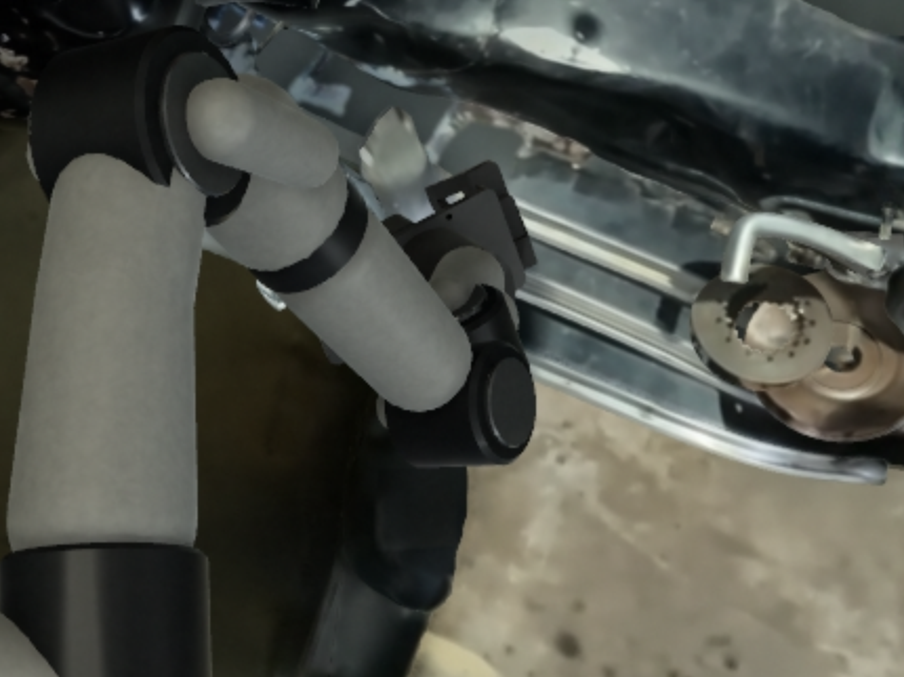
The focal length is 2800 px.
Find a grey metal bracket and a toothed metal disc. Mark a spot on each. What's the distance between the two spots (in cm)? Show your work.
Grey metal bracket: at (875, 251), depth ≈ 173.4 cm
Toothed metal disc: at (717, 305), depth ≈ 179.7 cm
Difference in the image plane ≈ 9.4 cm
Depth difference = 179.7 − 173.4 = 6.3 cm
Total distance = √(difference in the image plane² + depth difference²) = √(9.4² + 6.3²) = 11.3 cm
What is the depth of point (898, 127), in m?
1.756
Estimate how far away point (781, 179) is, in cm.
175.3
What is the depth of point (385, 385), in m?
1.390
